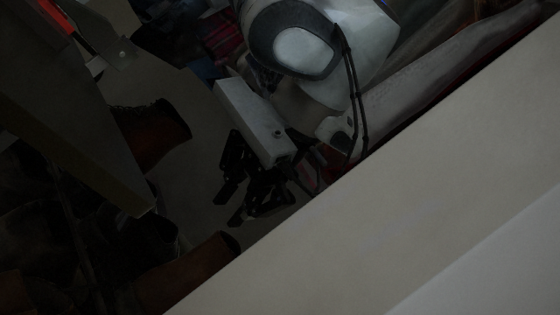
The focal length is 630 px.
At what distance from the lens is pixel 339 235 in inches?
20.50

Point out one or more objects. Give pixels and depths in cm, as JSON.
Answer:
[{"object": "garment", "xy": [501, 45], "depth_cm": 88.9}]

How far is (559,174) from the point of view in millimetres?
468

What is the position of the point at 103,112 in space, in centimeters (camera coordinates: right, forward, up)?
(-14.6, 52.4, 3.7)

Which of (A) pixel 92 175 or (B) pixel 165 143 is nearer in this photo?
(A) pixel 92 175

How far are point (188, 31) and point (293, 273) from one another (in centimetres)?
75.5

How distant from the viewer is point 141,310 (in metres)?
0.841

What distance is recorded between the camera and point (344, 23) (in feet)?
2.287

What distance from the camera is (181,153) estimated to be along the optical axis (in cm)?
171.8

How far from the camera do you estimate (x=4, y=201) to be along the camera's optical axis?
111.9cm

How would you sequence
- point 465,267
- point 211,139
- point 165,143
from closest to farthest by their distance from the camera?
point 465,267
point 165,143
point 211,139

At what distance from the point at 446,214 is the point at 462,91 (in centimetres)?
11.9

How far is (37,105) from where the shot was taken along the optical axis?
1.248ft

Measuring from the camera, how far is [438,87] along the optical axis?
900 mm

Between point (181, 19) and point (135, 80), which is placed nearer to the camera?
point (181, 19)

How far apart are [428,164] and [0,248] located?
76.1 centimetres

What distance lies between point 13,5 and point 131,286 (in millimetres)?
481

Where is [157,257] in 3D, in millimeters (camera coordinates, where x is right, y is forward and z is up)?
(-189, 981, -155)
